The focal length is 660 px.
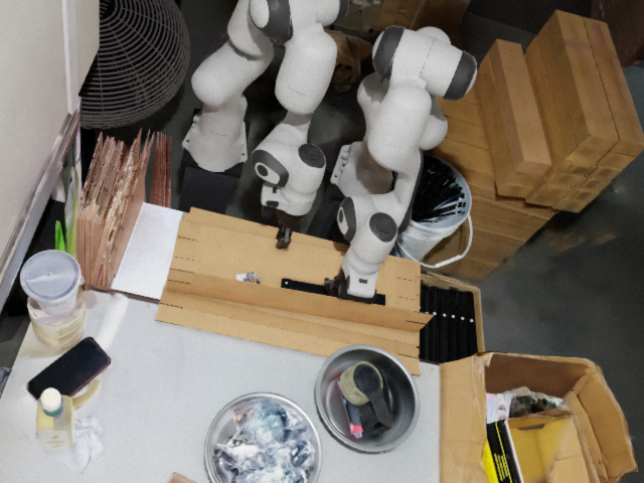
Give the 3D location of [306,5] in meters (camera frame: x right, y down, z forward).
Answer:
(-0.031, -0.462, 1.298)

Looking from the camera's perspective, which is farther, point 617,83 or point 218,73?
point 617,83

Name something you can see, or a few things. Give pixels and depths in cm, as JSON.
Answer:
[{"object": "flat cardboard sheet", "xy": [199, 312], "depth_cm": 160.8}, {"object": "black phone", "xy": [77, 363], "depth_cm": 141.9}, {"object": "upright flat cardboard blanks", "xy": [103, 223], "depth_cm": 149.2}, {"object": "sealed box", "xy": [578, 53], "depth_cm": 216.0}]

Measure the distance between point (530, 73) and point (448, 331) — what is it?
979 millimetres

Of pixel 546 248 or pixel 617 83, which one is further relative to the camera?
pixel 546 248

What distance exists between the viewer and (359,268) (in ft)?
5.103

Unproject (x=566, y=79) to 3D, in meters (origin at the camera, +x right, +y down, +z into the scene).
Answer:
(0.782, -0.517, 2.130)

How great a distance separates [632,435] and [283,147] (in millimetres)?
2089

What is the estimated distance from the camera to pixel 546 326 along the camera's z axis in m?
2.928

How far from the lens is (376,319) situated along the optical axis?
172.3cm

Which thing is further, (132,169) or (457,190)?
(457,190)

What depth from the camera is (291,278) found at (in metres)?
1.761

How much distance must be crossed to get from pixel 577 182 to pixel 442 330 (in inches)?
25.61

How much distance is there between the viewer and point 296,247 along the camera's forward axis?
1.817 m

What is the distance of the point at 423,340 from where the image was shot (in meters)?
2.052

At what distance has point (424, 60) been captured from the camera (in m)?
1.329

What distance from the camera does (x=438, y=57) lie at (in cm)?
132.8

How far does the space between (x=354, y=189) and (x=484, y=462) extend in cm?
80.6
